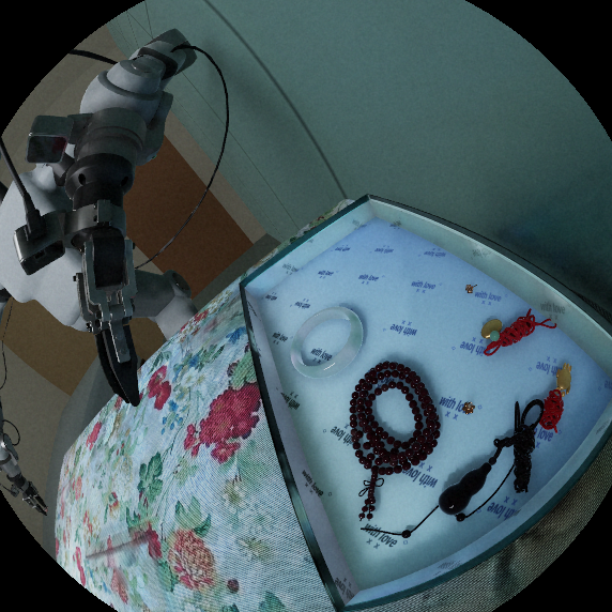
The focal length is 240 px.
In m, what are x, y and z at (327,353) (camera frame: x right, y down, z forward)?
(0.019, 0.041, 0.208)

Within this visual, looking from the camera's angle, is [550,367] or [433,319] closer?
[550,367]

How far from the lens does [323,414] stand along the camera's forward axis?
171 mm

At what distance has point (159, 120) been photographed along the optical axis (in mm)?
174

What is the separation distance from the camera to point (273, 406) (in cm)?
17.1

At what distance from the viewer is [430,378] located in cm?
14.6

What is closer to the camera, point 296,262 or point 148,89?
point 148,89

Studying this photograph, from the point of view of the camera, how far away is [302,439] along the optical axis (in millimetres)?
165

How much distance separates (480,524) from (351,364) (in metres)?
0.153

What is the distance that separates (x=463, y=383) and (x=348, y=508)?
110 millimetres

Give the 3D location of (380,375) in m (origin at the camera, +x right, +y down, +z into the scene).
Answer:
(0.052, 0.048, 0.160)

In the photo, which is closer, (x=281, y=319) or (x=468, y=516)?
(x=468, y=516)

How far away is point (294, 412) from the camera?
7.27 inches

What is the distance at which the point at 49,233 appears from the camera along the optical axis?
0.096 metres

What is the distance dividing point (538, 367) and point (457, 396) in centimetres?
6.3

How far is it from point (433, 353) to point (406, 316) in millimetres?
44

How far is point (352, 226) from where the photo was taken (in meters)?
0.314
